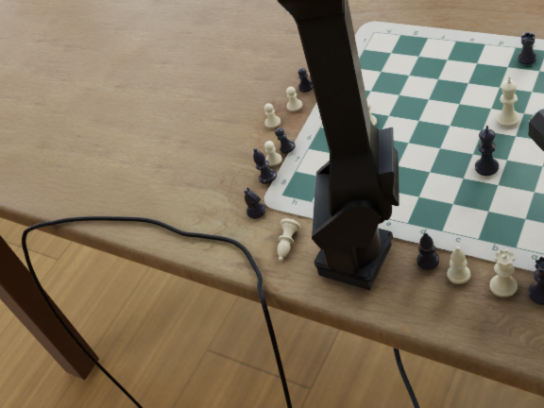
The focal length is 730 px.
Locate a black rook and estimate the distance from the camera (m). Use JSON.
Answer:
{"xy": [529, 39], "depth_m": 0.898}

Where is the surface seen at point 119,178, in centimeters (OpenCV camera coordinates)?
(-19.7, -3.2, 94.6)

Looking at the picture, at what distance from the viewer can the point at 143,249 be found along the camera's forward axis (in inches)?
33.91

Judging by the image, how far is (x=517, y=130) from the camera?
2.790 feet

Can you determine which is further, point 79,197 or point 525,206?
point 79,197

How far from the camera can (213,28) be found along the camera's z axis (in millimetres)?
1116

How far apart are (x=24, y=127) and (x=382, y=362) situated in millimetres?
869

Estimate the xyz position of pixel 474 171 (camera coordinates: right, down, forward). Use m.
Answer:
(0.227, -0.037, 0.825)

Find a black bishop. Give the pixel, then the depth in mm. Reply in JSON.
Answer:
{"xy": [427, 249], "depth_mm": 736}

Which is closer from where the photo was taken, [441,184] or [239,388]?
[441,184]

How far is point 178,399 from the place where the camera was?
1.57 metres

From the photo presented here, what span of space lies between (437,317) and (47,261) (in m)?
1.41

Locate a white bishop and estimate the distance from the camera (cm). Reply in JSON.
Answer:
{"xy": [460, 272], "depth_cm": 73.1}

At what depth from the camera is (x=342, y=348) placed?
156.7 cm

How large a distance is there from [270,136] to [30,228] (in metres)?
0.32

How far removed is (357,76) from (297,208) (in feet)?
0.96

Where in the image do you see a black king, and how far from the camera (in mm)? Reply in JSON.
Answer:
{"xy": [485, 135], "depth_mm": 779}

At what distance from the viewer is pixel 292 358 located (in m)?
1.58

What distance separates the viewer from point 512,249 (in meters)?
0.75

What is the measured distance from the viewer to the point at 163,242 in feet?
2.82

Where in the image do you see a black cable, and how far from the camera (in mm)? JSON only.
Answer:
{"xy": [86, 218], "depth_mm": 905}

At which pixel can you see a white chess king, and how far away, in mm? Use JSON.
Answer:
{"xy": [504, 117], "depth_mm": 851}

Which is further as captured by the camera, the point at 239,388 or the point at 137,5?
the point at 239,388
